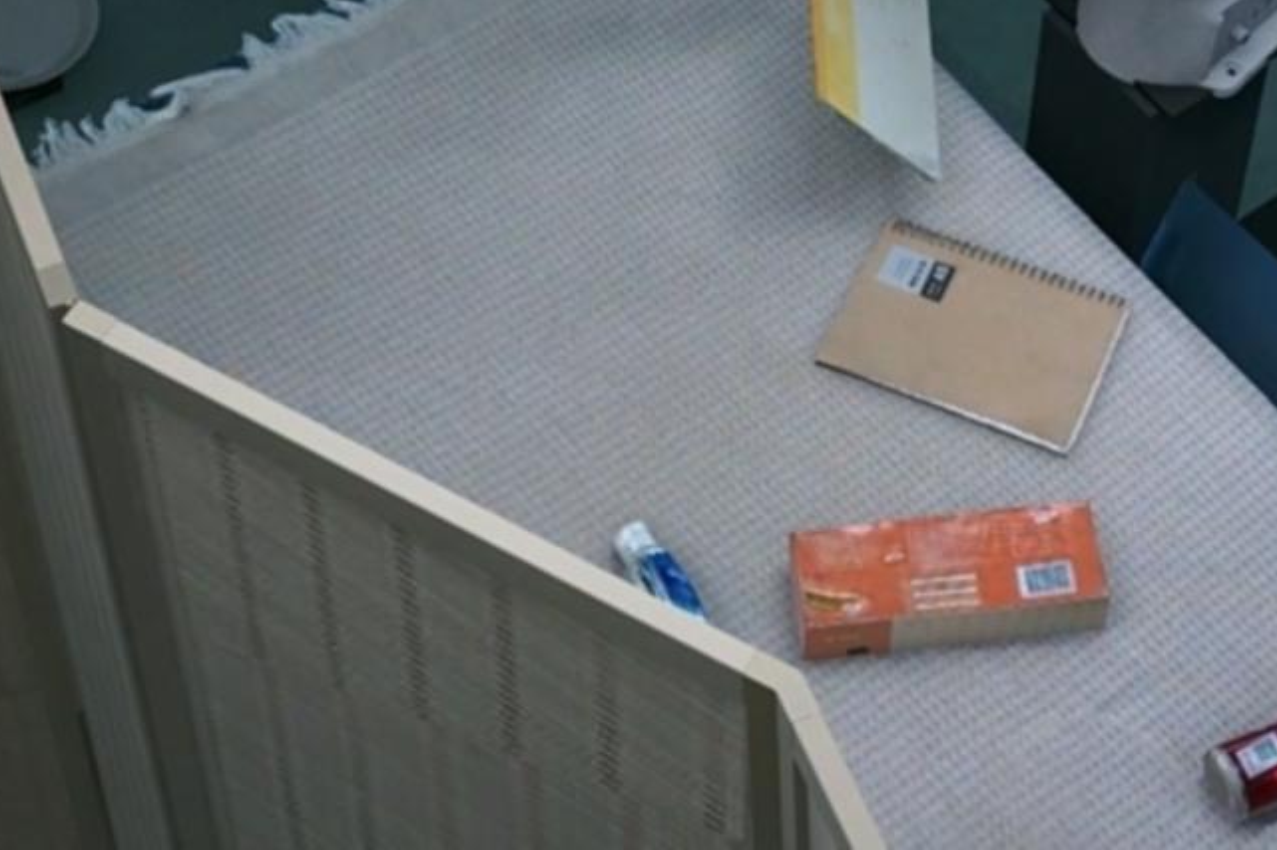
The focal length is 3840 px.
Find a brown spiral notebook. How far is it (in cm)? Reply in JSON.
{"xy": [1028, 361], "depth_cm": 304.0}
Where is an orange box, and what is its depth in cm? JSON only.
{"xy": [929, 578], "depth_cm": 286.4}
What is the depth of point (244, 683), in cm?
211.8
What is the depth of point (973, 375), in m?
3.03
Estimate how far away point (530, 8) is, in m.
3.23
